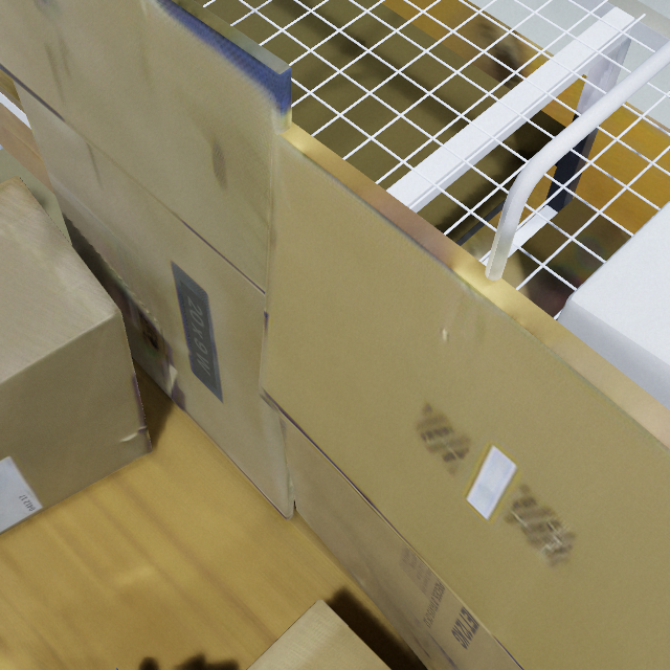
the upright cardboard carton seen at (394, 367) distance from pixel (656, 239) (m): 0.226
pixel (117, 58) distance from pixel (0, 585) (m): 0.793
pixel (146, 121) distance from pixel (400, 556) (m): 0.516
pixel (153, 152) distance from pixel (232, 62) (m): 0.229
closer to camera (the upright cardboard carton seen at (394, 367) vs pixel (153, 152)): upright cardboard carton seen at (394, 367)
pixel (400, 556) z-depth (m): 1.017
